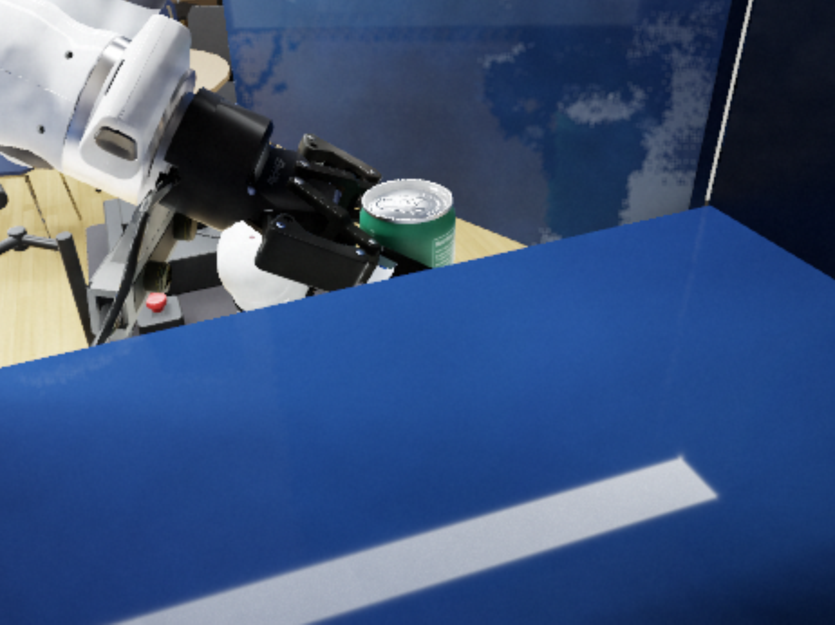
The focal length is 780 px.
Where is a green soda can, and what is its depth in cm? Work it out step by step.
Pixel: (423, 239)
Edge pixels: (360, 223), (455, 223)
Size in pixels = 455 − 360 = 95 px
Actual size ≈ 5.6 cm
Depth = focal length × actual size ÷ size in pixels = 780 × 5.6 ÷ 95 = 46.0 cm
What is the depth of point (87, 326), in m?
1.23
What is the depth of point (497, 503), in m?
0.27
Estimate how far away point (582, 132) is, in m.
0.47
